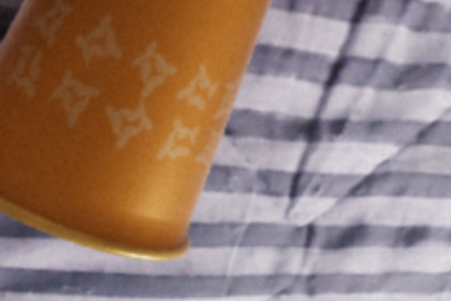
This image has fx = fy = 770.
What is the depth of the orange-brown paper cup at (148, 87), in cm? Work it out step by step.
Real span ~ 5.7 cm
Opposite edges: (13, 20), (226, 126)
Span in pixels = sqrt((226 - 13)**2 + (126 - 20)**2) = 238 px
Depth = focal length * real span / span in pixels = 770 * 5.7 / 238 = 18.4 cm
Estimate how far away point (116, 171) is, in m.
0.19
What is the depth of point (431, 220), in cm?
30.2
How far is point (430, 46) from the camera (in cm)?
26.9
